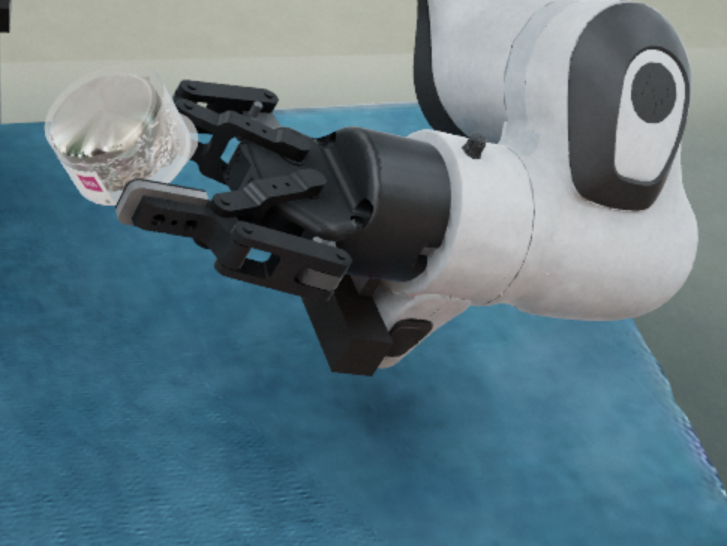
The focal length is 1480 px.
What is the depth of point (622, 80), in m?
0.764
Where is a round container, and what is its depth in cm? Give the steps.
Location: (104, 119)
Endpoints: (51, 140), (155, 88)
Size in pixels = √((155 - 51)² + (140 - 88)²) = 116 px
True size ≈ 5.2 cm
Distance = focal length · true size / size in pixels = 1480 · 5.2 / 116 = 66.3 cm
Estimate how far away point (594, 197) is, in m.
0.779
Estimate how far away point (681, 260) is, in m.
0.826
